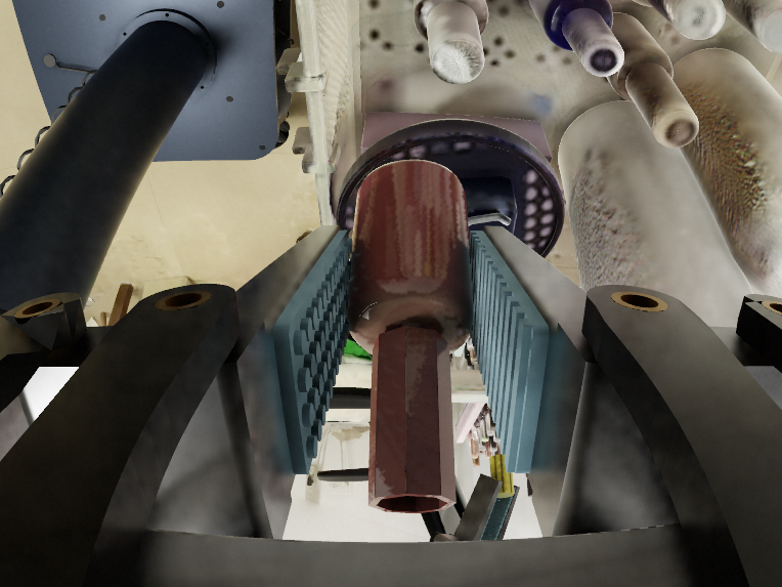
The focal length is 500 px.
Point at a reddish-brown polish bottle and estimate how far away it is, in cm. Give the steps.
Position in the image: (407, 236)
Edges: (351, 334), (468, 338)
Size in pixels = √((468 - 351)² + (338 - 334)²) = 117 px
Actual size ≈ 2.6 cm
Depth = focal length × actual size / size in pixels = 500 × 2.6 / 117 = 11.1 cm
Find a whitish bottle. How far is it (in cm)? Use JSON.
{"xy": [756, 161], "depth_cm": 14.8}
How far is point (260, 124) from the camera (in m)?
0.808
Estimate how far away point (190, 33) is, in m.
0.610
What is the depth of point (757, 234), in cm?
14.7
